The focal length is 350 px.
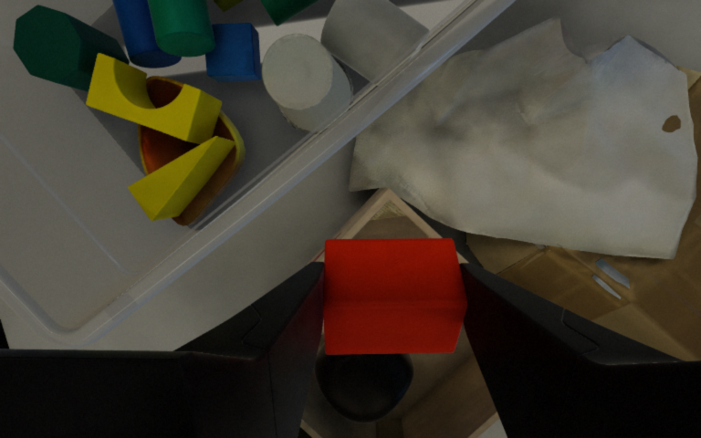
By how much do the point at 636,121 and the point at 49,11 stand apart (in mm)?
315

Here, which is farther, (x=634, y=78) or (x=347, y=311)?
(x=634, y=78)

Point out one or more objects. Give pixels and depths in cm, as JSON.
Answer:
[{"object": "orange-brown toy", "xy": [209, 188], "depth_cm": 23.0}, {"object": "green toy block", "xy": [46, 33], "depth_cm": 19.3}, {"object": "red block", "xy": [391, 307], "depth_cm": 9.7}, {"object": "white sheet", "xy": [451, 151], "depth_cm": 18.4}, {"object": "white cylinder", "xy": [299, 75], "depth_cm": 18.0}, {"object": "blue block", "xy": [224, 60], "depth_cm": 21.4}]

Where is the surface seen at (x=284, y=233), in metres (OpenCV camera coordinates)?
(-0.046, 0.010, 0.246)

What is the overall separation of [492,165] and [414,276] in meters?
0.097

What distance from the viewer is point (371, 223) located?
0.239m

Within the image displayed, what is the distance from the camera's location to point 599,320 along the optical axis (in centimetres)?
20.0

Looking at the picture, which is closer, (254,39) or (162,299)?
(254,39)

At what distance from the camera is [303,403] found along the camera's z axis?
8.3 cm

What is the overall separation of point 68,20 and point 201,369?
0.241 m

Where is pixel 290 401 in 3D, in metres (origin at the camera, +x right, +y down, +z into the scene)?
(-0.012, 0.038, 0.072)

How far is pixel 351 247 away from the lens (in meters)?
0.108

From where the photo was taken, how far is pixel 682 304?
0.610 feet

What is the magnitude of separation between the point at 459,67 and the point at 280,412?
0.467 feet

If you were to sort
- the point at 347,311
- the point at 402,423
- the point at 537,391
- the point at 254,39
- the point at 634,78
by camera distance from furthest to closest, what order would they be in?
the point at 402,423, the point at 254,39, the point at 634,78, the point at 347,311, the point at 537,391

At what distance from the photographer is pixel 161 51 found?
0.207 m

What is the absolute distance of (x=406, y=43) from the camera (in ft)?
0.610

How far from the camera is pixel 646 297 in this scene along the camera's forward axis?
7.34 inches
